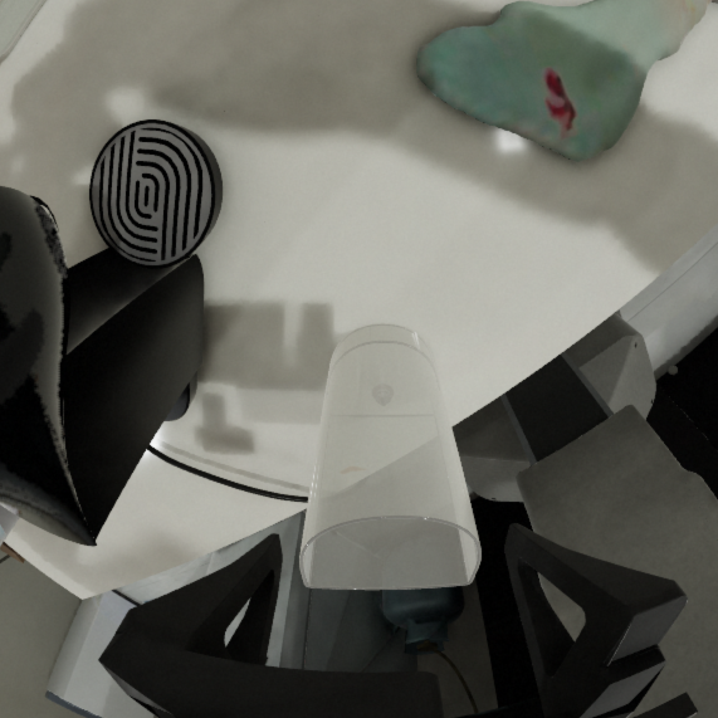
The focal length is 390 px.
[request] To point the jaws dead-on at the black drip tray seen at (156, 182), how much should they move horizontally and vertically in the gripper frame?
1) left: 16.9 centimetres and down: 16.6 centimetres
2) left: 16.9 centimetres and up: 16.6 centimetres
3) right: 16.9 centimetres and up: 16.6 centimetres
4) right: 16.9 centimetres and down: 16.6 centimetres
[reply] 2)
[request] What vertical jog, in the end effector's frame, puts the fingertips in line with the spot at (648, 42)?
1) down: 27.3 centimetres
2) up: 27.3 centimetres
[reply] 2)
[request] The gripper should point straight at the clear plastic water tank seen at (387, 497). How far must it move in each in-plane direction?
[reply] left: 0.2 centimetres and up: 0.9 centimetres
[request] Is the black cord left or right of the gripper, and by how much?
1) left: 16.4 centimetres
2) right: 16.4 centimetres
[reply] 1)
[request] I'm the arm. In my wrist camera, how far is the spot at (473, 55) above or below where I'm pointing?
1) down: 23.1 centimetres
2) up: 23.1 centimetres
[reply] 2)
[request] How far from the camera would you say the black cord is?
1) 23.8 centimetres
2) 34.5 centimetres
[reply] 2)
